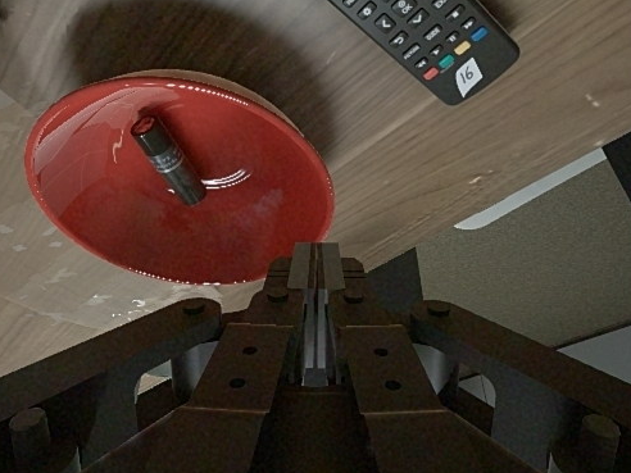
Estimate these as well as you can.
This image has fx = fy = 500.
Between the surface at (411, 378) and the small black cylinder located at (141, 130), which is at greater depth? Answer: The small black cylinder located at (141, 130) is further away.
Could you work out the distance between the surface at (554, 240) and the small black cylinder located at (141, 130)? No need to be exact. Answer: It comes to 178 cm.
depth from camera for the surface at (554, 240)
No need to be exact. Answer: 178 cm.
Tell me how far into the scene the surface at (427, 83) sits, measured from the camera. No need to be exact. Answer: It's 25 cm away.
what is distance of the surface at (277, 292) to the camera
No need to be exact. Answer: Estimated at 11 cm.
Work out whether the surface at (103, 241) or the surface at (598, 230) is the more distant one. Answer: Probably the surface at (598, 230).
